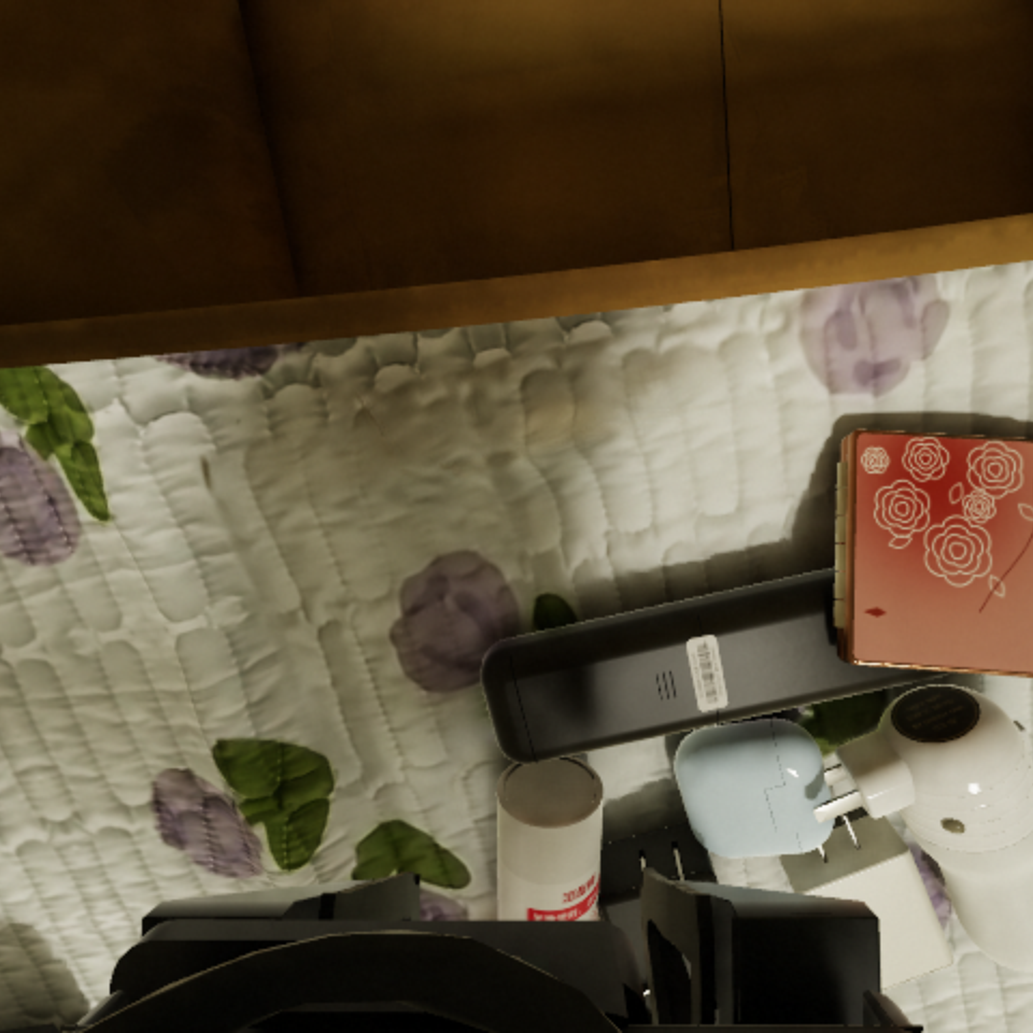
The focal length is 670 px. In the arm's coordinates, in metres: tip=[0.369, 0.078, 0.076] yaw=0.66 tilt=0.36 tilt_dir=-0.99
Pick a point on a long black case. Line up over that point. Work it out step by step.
Long black case: pixel (715, 640)
Where the gripper would land: (543, 759)
Error right in the image ≈ 0.054 m
Error up in the image ≈ 0.045 m
Image right, in the arm's axes = (cos(yaw), sin(yaw)) = (cos(0.66), sin(0.66)) = (0.790, 0.613)
Image up, in the arm's axes = (-sin(yaw), cos(yaw)) = (-0.613, 0.790)
Move = error right × image right + error up × image up = 0.054 × (0.790, 0.613) + 0.045 × (-0.613, 0.790) = (0.015, 0.069) m
New position = tip + move = (0.369, 0.078) + (0.015, 0.069) = (0.384, 0.147) m
Distance to move = √(0.015² + 0.069²) = 0.071 m
Lined up to begin with (within 0.02 m)? 0.071 ≥ 0.02, so no
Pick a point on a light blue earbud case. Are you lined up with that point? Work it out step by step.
Light blue earbud case: pixel (760, 782)
Where the gripper would land: (543, 759)
Error right in the image ≈ 0.073 m
Error up in the image ≈ -0.011 m
Image right, in the arm's axes = (cos(yaw), sin(yaw)) = (cos(0.66), sin(0.66)) = (0.790, 0.613)
Image up, in the arm's axes = (-sin(yaw), cos(yaw)) = (-0.613, 0.790)
Move = error right × image right + error up × image up = 0.073 × (0.790, 0.613) + (-0.011) × (-0.613, 0.790) = (0.064, 0.036) m
New position = tip + move = (0.369, 0.078) + (0.064, 0.036) = (0.433, 0.114) m
Distance to move = √(0.064² + 0.036²) = 0.073 m
Lined up (within 0.02 m)? 0.073 ≥ 0.02, so no
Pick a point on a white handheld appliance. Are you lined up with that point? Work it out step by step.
White handheld appliance: pixel (999, 827)
Where the gripper would land: (543, 759)
Error right in the image ≈ 0.140 m
Error up in the image ≈ -0.009 m
Image right, in the arm's axes = (cos(yaw), sin(yaw)) = (cos(0.66), sin(0.66)) = (0.790, 0.613)
Image up, in the arm's axes = (-sin(yaw), cos(yaw)) = (-0.613, 0.790)
Move = error right × image right + error up × image up = 0.140 × (0.790, 0.613) + (-0.009) × (-0.613, 0.790) = (0.116, 0.079) m
New position = tip + move = (0.369, 0.078) + (0.116, 0.079) = (0.485, 0.157) m
Distance to move = √(0.116² + 0.079²) = 0.140 m
Lined up (within 0.02 m)? 0.140 ≥ 0.02, so no
